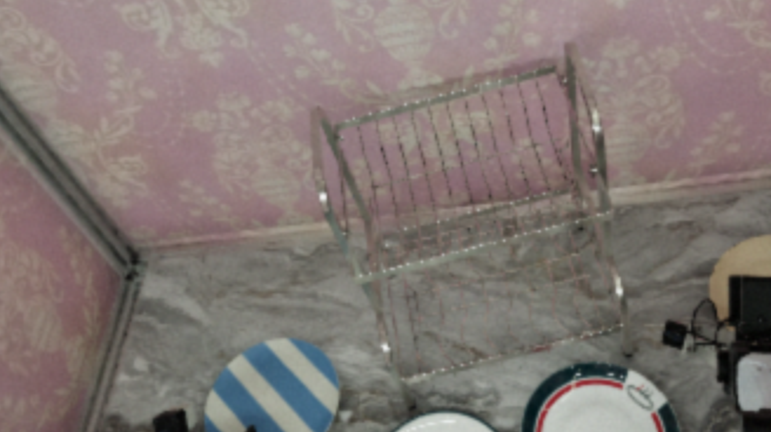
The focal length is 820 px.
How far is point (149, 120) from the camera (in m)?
1.226
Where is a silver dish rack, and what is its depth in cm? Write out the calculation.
Location: (377, 301)
Opposite edges: (348, 261), (608, 196)
Size in the image = sqrt((608 - 348)^2 + (261 - 196)^2) = 268 px
True size ≈ 32.1 cm
Distance from the camera = focal length * true size / size in the image = 820 * 32.1 / 268 = 98.2 cm
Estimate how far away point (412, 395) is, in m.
1.143
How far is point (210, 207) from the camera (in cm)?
138.1
